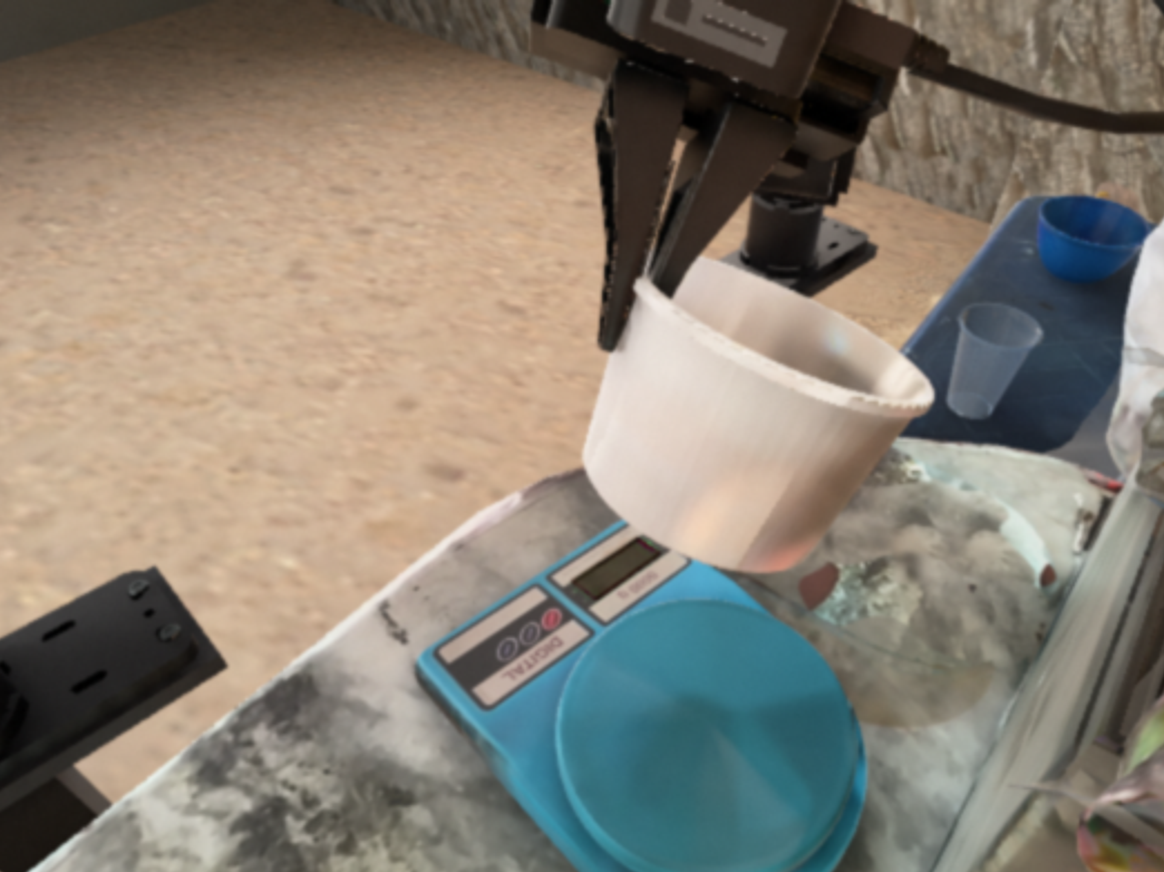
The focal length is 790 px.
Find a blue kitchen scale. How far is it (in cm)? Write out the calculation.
Location: (656, 761)
Opposite edges: (546, 834), (790, 626)
Span in pixels = sqrt((790 - 546)^2 + (834 - 626)^2) = 321 px
True span ≈ 14.2 cm
Depth = focal length * true span / span in pixels = 790 * 14.2 / 321 = 34.9 cm
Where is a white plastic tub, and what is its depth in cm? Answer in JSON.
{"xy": [759, 431], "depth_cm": 22.2}
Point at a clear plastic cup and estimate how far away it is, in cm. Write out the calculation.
Location: (1013, 335)
Opposite edges: (987, 416), (1004, 305)
Span in pixels = sqrt((1004 - 987)^2 + (416 - 305)^2) = 112 px
True span ≈ 10.3 cm
Depth = focal length * true span / span in pixels = 790 * 10.3 / 112 = 72.7 cm
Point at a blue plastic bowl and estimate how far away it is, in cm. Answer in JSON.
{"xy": [1075, 221], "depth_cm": 97.4}
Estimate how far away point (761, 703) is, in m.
0.351
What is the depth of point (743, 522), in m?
0.239
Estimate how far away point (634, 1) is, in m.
0.148
